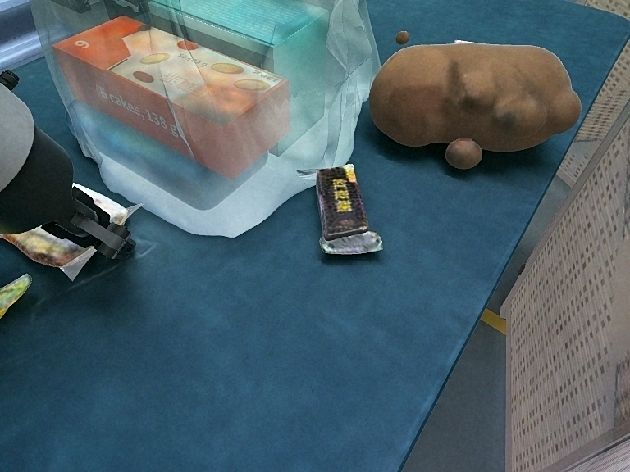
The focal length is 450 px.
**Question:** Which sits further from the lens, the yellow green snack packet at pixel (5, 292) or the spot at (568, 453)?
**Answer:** That's the spot at (568, 453).

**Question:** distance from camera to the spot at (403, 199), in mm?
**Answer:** The spot at (403, 199) sits about 496 mm away.

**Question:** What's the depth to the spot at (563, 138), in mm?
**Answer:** 576 mm from the camera.

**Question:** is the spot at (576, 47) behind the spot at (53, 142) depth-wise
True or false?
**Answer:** true

